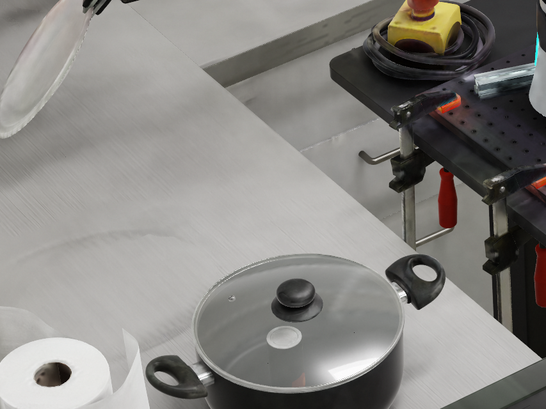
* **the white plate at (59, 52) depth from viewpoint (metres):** 3.47
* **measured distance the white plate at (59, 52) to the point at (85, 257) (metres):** 0.32
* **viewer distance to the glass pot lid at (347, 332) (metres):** 2.96
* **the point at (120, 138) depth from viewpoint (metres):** 3.51
